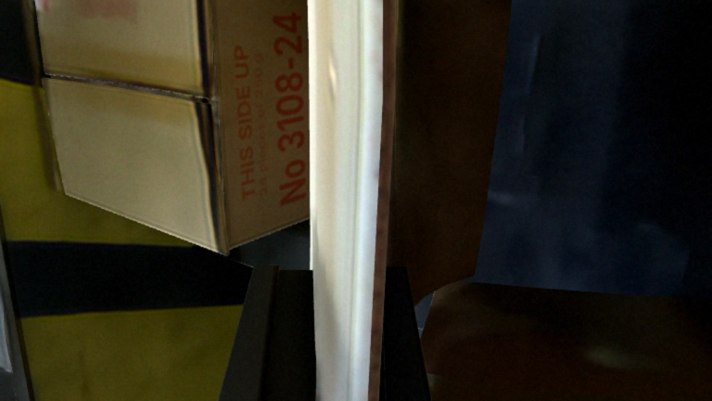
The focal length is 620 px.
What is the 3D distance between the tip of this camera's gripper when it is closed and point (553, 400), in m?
0.31

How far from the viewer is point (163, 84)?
57.2cm

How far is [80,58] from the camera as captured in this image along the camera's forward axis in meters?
0.65

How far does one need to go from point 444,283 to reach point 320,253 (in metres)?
0.43

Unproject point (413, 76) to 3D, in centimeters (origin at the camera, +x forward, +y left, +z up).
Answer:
(40.8, -3.7, 8.1)

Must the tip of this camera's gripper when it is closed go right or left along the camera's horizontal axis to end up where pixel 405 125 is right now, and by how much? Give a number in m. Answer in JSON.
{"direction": "right", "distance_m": 0.037}

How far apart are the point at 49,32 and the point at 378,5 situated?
2.390 ft

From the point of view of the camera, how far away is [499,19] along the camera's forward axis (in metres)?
0.46

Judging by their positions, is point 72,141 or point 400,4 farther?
point 72,141

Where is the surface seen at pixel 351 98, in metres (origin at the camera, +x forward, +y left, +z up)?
(0.065, 0.000, 0.011)

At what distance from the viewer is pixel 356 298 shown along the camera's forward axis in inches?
2.60

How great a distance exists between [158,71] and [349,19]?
0.55 meters

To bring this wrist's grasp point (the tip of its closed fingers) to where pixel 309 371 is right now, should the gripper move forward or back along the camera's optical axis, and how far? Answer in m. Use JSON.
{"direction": "back", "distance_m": 0.021}

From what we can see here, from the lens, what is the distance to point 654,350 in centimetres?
43.1

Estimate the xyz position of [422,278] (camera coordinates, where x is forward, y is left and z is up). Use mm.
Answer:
(479, -51, -60)

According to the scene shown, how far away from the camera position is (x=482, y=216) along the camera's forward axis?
50.9cm

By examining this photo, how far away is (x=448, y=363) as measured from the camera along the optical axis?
1.364 feet

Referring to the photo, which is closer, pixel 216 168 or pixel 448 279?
pixel 448 279

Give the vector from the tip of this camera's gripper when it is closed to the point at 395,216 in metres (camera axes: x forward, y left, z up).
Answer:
(0.261, -0.029, 0.012)

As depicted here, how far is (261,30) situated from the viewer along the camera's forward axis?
56.5cm

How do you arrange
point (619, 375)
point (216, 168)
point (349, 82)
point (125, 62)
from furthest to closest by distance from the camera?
point (125, 62)
point (216, 168)
point (619, 375)
point (349, 82)

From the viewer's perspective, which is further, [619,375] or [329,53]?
[619,375]

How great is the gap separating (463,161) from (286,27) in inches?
8.96

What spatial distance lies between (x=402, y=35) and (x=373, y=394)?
32.8cm

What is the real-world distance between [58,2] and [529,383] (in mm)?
594

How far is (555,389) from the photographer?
391mm

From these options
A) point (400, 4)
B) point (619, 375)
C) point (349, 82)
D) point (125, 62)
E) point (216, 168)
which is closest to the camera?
point (349, 82)
